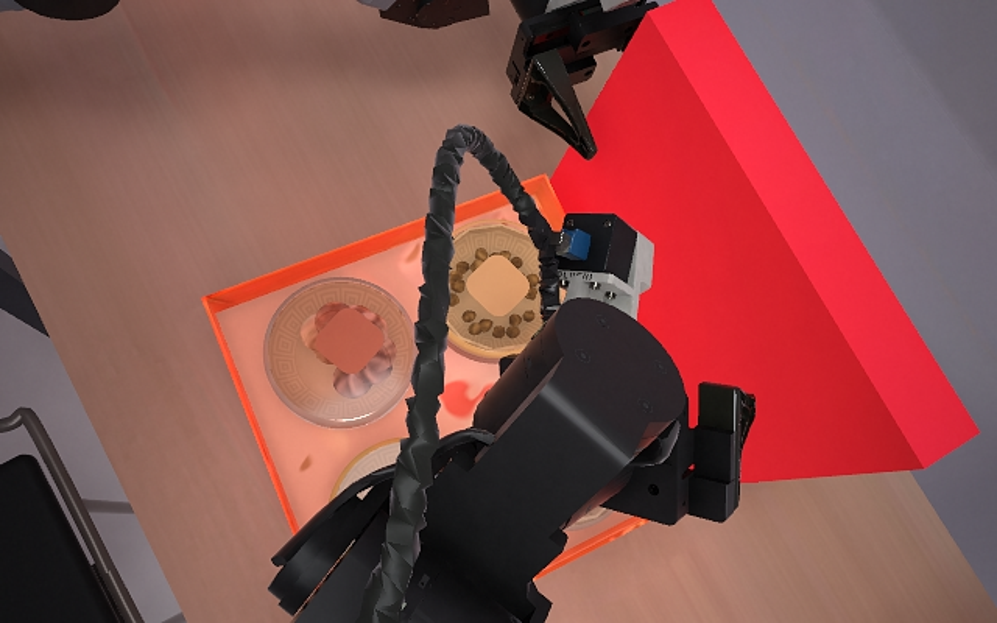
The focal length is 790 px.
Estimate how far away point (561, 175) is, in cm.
65.4
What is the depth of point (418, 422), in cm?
19.4
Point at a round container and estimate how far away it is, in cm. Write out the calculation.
Position in the image: (359, 371)
Opposite edges: (340, 277), (340, 426)
Size in pixels = 426 - 277 = 149 px
Real size ≈ 11.2 cm
Depth = focal length * real size / size in pixels = 790 * 11.2 / 149 = 59.4 cm
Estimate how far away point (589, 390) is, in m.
0.255
